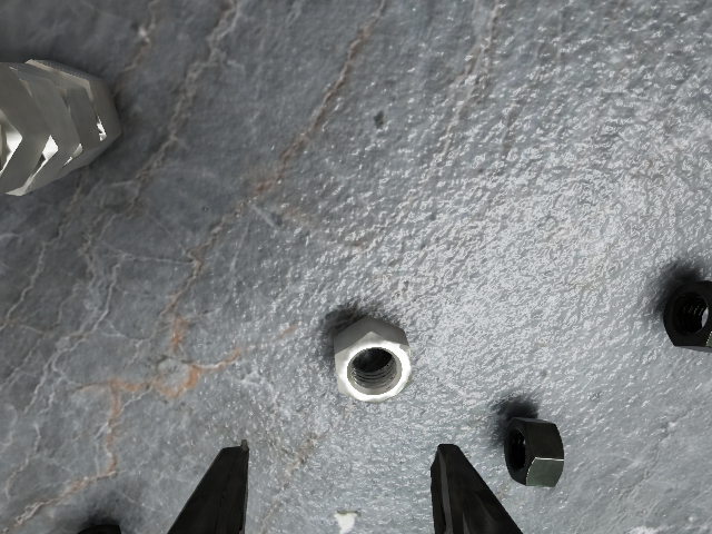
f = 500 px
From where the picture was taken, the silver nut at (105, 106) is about 129 mm away.
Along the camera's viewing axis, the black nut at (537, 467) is 165 mm out.
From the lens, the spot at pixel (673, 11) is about 137 mm away.
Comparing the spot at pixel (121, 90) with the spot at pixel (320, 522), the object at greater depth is the spot at pixel (320, 522).
